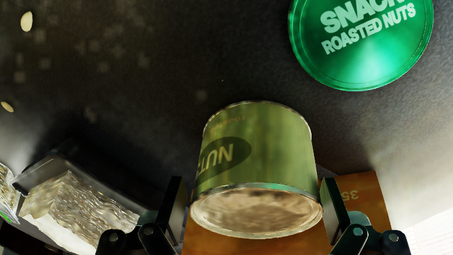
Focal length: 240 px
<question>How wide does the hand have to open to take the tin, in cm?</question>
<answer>7.2 cm</answer>
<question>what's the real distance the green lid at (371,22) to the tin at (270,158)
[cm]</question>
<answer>9.1 cm</answer>
